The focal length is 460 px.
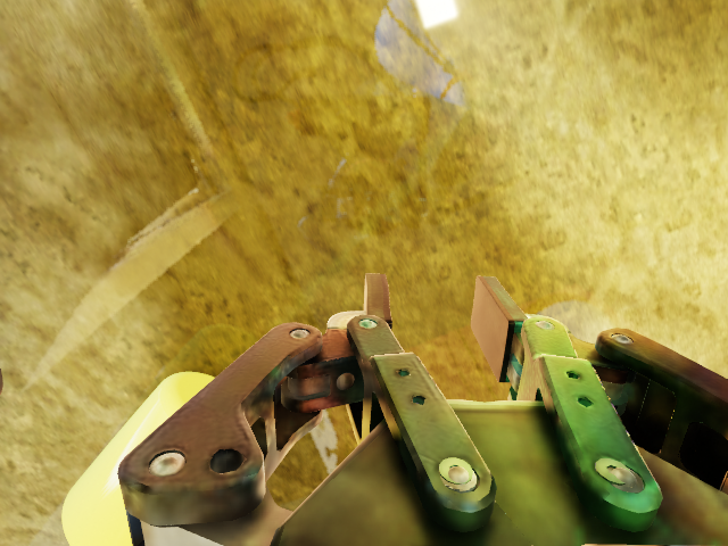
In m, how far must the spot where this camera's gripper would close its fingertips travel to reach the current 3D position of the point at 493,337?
0.032

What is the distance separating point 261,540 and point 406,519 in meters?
0.024

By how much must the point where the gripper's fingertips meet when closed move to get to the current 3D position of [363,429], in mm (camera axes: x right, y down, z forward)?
(-24, 28, -63)

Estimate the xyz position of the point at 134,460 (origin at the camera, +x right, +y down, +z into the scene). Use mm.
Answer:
(-39, 32, 78)

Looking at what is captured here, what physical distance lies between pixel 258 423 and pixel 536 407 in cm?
6.1

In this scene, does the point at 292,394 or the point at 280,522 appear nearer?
the point at 280,522

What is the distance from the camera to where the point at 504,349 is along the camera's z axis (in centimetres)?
13.9

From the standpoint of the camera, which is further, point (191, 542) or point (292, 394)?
point (292, 394)

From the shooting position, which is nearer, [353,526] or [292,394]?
[353,526]

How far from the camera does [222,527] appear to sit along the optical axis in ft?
0.251

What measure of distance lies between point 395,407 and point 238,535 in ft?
0.110

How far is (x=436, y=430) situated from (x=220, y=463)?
3.9cm

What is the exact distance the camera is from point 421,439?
0.080 meters

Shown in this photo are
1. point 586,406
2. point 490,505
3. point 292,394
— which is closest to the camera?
point 490,505

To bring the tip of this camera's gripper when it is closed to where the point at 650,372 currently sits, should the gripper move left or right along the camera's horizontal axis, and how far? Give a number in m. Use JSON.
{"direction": "right", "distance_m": 0.046}

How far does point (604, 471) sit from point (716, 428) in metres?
0.046

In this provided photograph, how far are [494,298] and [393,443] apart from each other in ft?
0.250

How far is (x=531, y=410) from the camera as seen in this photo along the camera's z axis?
0.322 feet

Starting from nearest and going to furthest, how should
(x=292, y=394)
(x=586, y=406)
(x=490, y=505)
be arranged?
(x=490, y=505), (x=586, y=406), (x=292, y=394)

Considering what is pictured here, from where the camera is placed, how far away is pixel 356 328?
4.83 inches

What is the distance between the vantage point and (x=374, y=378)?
9.8 centimetres

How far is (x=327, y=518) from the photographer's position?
7.2 centimetres

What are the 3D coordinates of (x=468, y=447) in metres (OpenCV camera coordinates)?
(0.018, 0.030, 0.079)

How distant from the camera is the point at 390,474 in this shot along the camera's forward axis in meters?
0.080

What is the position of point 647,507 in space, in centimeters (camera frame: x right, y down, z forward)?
(4.2, 3.5, 6.9)

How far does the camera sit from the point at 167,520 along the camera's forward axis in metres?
0.075
